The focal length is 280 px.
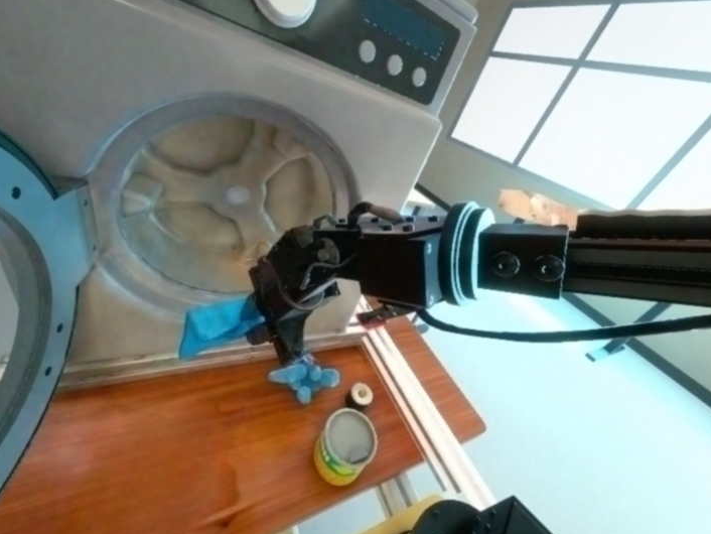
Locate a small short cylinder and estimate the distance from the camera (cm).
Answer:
(352, 398), 40.5 cm

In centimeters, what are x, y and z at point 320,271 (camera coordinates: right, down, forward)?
(-2.1, 0.2, 16.9)

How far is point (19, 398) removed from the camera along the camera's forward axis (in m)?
0.19

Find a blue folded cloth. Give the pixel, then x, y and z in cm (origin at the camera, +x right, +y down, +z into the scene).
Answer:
(210, 325), at (-13.9, 5.6, 26.5)

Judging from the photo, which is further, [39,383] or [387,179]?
[387,179]

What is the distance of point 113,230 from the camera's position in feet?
0.87

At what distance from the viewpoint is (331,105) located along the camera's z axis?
0.25 metres

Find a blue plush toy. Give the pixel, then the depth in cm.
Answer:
(301, 378), 39.6 cm

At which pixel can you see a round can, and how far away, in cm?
(344, 478), 32.3 cm

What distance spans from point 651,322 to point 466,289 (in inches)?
2.60

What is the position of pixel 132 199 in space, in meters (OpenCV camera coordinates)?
(-0.226, -0.068, 0.277)

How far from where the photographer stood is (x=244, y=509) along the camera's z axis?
0.951ft

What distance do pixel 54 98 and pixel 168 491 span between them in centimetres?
35.4

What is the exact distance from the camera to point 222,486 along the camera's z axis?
29.9cm

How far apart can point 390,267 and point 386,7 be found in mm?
253

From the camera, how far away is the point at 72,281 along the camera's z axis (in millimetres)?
221

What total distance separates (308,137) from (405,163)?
0.378 feet

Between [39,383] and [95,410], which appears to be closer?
[39,383]

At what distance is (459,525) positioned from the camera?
220mm

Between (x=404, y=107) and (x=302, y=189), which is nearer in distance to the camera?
(x=404, y=107)

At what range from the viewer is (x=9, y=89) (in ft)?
0.55
